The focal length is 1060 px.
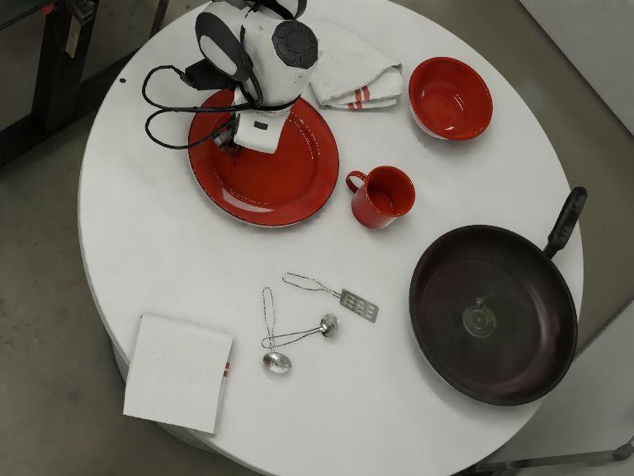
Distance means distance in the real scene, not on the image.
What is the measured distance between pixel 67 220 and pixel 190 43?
74.7cm

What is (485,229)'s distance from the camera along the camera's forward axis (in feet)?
5.998

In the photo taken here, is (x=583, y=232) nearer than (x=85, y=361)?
No

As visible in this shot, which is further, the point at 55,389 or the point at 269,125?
the point at 55,389

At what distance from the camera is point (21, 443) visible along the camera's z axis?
221.7 centimetres

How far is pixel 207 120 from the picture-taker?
1.752 m

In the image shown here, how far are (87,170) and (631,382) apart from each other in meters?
1.298

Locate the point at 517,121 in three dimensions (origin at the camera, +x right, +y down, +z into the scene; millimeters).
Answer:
(378, -220, 1998)

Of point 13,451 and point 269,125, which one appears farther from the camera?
point 13,451

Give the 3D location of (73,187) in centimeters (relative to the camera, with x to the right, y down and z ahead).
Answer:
(-56.1, -11.7, 244.3)

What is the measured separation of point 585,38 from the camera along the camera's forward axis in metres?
2.969

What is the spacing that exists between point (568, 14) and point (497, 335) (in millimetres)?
1444

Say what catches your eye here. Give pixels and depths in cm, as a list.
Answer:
- white towel (186,368): 160.9 cm
- red bowl (442,112): 194.0 cm
- metal spoon (274,368): 165.9 cm
- black frying pan (486,298): 184.2 cm
- small metal utensil (346,292): 175.8 cm
- small steel ladle (329,325): 172.2 cm

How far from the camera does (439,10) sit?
2.976 m

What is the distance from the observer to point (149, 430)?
231.5cm

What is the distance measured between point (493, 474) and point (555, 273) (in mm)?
869

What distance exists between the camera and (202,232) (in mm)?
1712

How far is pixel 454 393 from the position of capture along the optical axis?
1.766m
